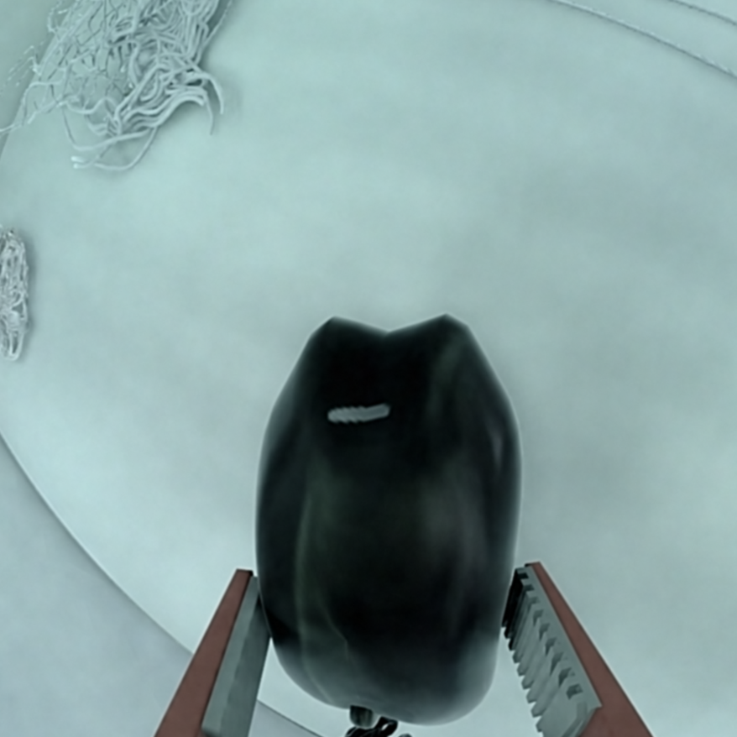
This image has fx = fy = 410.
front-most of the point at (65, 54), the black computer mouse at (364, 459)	the black computer mouse at (364, 459)
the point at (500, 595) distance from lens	3 in
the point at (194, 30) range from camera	5 in
